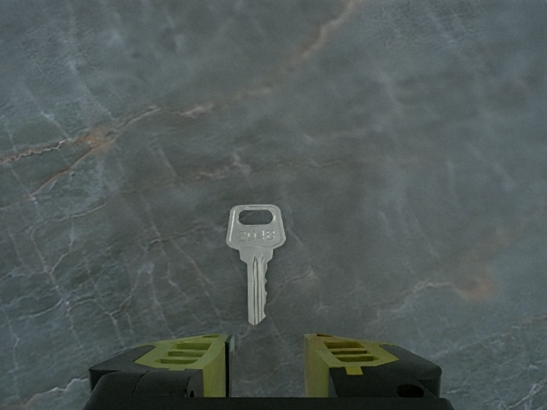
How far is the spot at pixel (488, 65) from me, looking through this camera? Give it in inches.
9.3 in.
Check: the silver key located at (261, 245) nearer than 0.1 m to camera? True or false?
False.
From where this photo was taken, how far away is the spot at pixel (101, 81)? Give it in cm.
21.3 cm.
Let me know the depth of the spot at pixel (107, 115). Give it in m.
0.214 m.
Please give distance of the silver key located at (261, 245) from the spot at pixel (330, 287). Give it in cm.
3.6 cm.
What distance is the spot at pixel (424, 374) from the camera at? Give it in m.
0.116 m.
